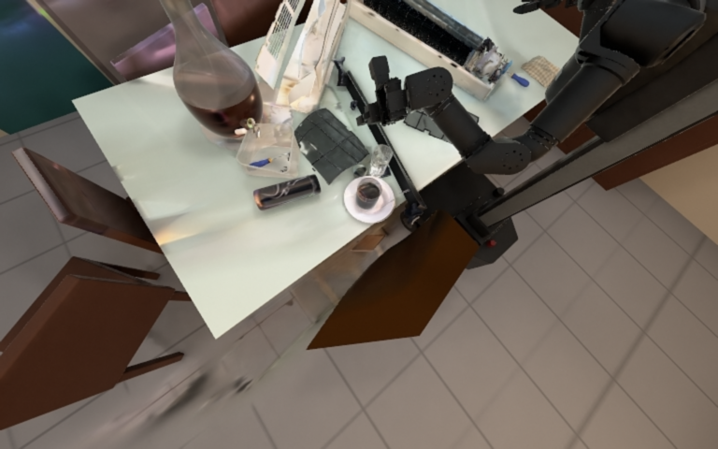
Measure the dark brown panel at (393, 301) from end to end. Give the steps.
True size ≈ 74.3 cm
Opposite edges: (355, 344), (460, 226)
Apparent size = √((460 - 355)² + (344 - 226)²) = 158 px
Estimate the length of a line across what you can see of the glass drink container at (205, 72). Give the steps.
True size ≈ 20.9 cm
Opposite edges: (179, 96), (231, 49)
Apparent size = √((231 - 179)² + (96 - 49)²) = 70 px
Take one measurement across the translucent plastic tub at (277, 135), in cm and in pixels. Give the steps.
True size ≈ 20.3 cm
Opposite edges: (240, 147), (300, 152)
Apparent size = √((300 - 240)² + (152 - 147)²) = 60 px
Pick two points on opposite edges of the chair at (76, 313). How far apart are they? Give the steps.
True size ≈ 50.7 cm
Opposite edges: (60, 270), (105, 390)
Apparent size = √((105 - 60)² + (390 - 270)²) = 128 px
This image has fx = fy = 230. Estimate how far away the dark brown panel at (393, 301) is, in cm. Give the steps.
Distance from the camera = focal length · true size / apparent size = 230 · 74.3 / 158 = 108.2 cm
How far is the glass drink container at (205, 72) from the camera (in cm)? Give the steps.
Distance from the camera = focal length · true size / apparent size = 230 · 20.9 / 70 = 68.7 cm
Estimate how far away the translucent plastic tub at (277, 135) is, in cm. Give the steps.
Distance from the camera = focal length · true size / apparent size = 230 · 20.3 / 60 = 77.8 cm
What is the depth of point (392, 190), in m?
0.857
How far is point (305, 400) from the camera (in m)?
1.248
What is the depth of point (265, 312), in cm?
137.1
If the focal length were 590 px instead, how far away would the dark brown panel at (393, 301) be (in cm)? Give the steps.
Distance from the camera = focal length · true size / apparent size = 590 · 74.3 / 158 = 277.4 cm
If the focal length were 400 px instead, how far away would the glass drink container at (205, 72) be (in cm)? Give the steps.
Distance from the camera = focal length · true size / apparent size = 400 · 20.9 / 70 = 119.4 cm
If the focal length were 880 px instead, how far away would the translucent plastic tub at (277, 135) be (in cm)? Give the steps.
Distance from the camera = focal length · true size / apparent size = 880 · 20.3 / 60 = 297.7 cm
